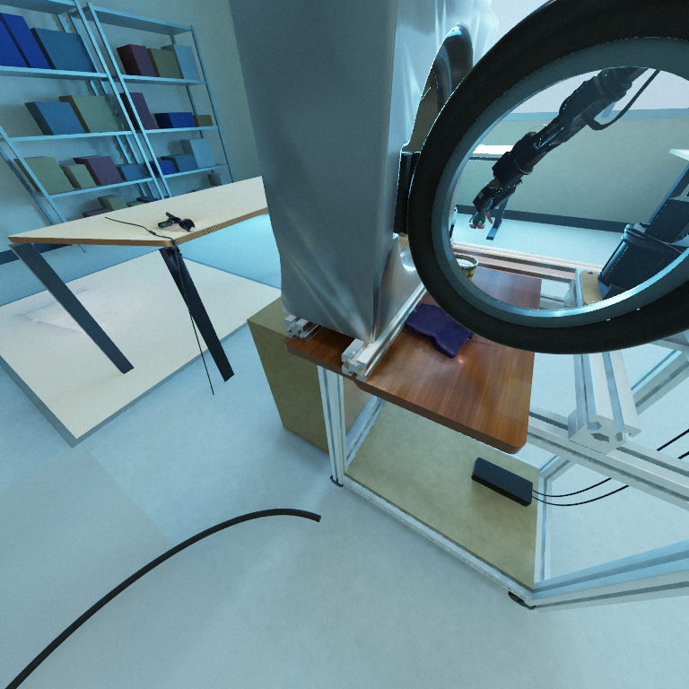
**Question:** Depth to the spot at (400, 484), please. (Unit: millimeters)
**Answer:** 828 millimetres

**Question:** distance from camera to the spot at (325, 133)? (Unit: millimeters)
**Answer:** 235 millimetres

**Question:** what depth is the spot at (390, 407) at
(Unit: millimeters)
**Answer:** 1045 millimetres

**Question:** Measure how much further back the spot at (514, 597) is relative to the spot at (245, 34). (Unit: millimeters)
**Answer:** 475 millimetres

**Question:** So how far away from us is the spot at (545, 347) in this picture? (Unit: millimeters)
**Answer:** 241 millimetres

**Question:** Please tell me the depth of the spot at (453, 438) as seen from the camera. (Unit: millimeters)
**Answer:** 941 millimetres

